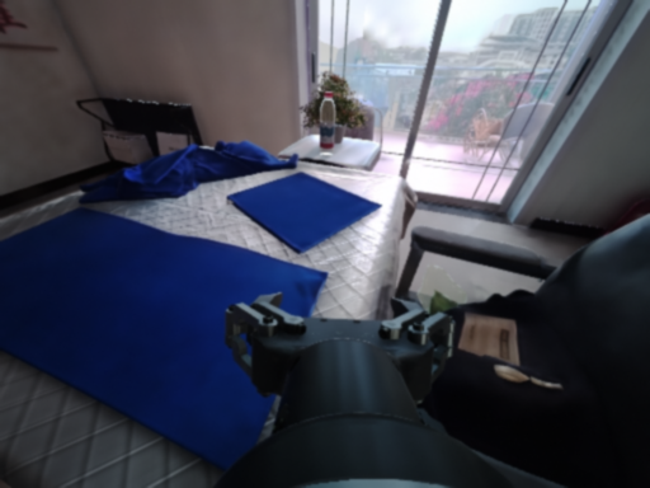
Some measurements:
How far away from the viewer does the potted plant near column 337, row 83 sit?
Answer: 1035 mm
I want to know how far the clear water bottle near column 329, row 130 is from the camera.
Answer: 919 mm
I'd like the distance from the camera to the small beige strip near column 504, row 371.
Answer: 381 mm
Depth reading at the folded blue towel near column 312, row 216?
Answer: 578 mm
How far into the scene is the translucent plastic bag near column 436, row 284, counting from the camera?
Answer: 638 mm
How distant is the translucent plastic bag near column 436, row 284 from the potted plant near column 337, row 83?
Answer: 967 mm
